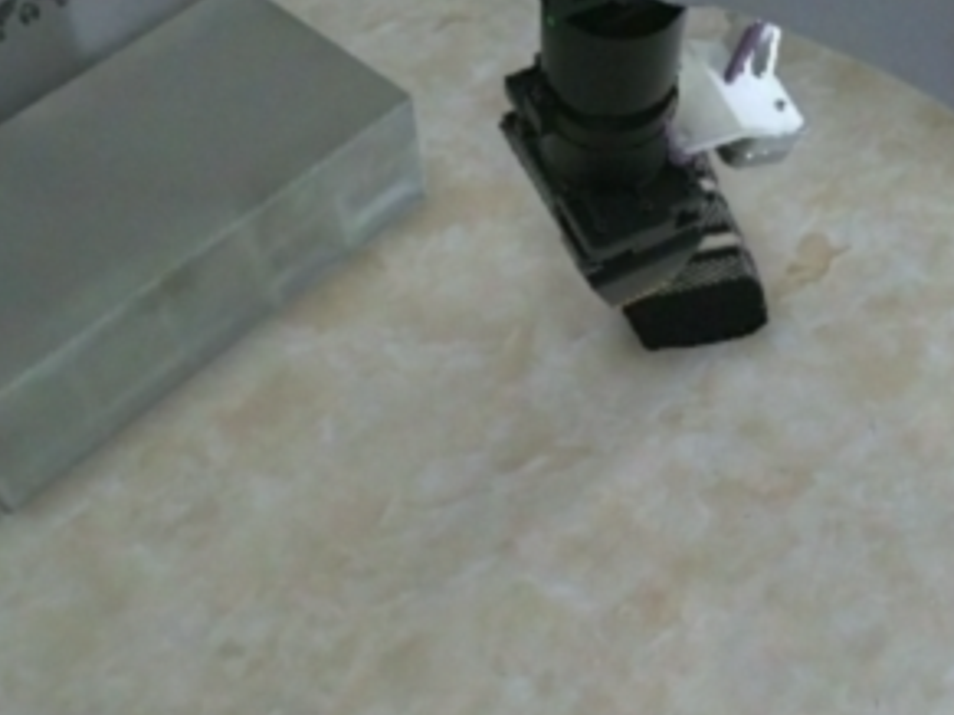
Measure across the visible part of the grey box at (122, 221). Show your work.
Real size ≈ 17.1 cm
Edges: (33, 105), (223, 353)
Apparent size = √((223 - 33)² + (353 - 105)²) = 312 px
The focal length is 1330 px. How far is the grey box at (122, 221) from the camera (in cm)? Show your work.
Depth = focal length · real size / apparent size = 1330 · 17.1 / 312 = 72.9 cm
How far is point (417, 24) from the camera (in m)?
0.900
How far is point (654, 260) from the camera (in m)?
0.617
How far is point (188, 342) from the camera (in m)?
0.722
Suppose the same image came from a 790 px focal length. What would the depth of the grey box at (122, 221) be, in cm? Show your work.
Depth = focal length · real size / apparent size = 790 · 17.1 / 312 = 43.3 cm
